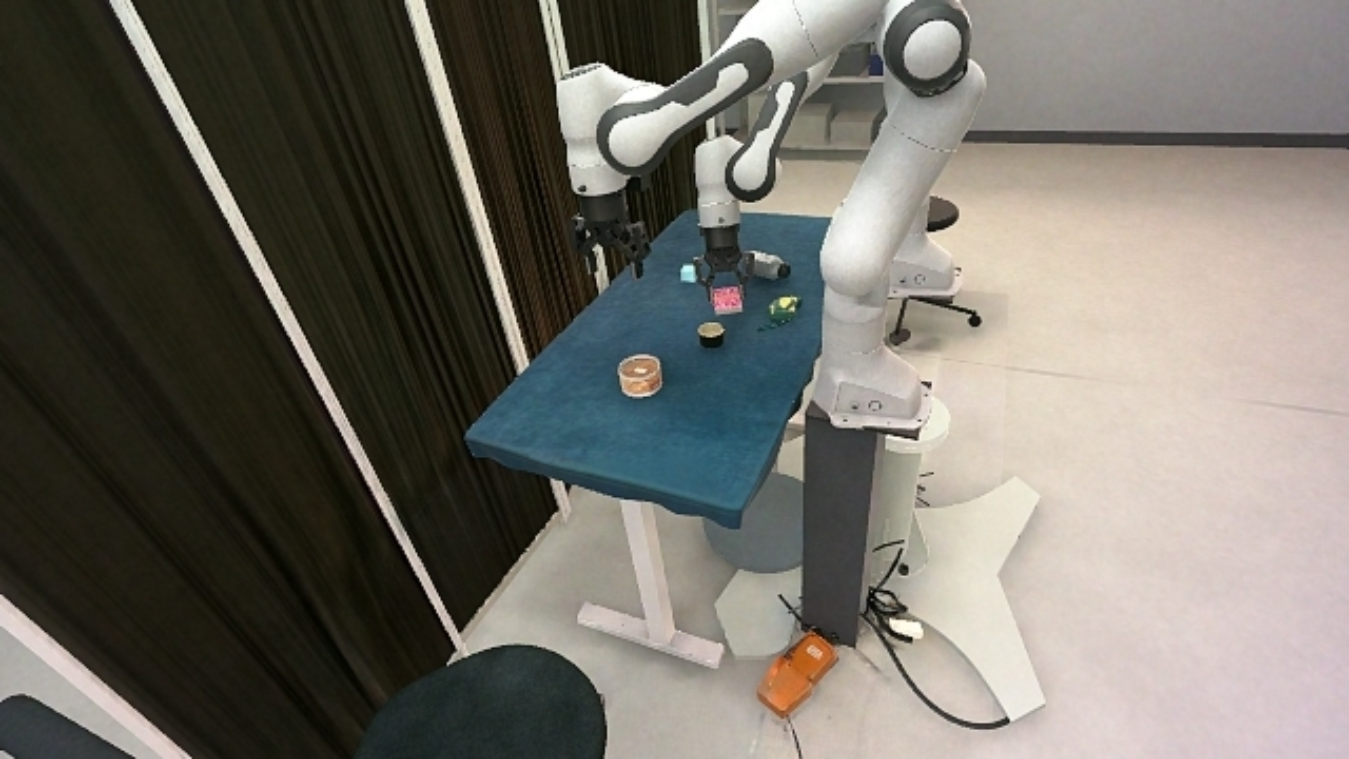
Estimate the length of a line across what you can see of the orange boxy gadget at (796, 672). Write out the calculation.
Physical span ≈ 22.4 cm
Edge pixels: (768, 708), (826, 636)
Span in pixels = √((826 − 768)² + (708 − 636)²) = 92 px
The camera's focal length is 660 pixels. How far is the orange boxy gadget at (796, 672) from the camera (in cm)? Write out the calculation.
Depth = focal length × physical span ÷ span in pixels = 660 × 22.4 ÷ 92 = 160.7 cm
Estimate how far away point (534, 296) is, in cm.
180.6
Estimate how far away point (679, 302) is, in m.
1.668
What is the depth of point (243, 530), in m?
1.080
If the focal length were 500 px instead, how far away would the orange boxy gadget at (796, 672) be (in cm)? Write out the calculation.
Depth = focal length × physical span ÷ span in pixels = 500 × 22.4 ÷ 92 = 121.7 cm
